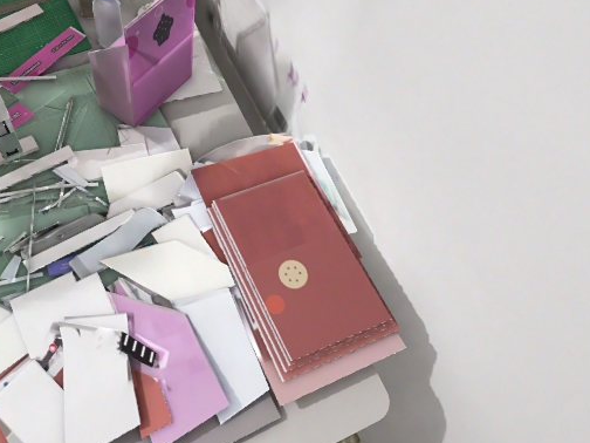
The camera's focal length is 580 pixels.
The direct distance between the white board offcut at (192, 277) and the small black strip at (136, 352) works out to 16 cm.
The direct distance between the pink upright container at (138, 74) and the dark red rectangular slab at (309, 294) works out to 51 cm.
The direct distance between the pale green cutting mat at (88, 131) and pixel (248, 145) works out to 33 cm.
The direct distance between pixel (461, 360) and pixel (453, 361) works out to 3 cm.
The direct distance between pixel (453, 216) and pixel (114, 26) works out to 81 cm.
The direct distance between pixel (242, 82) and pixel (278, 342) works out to 77 cm.
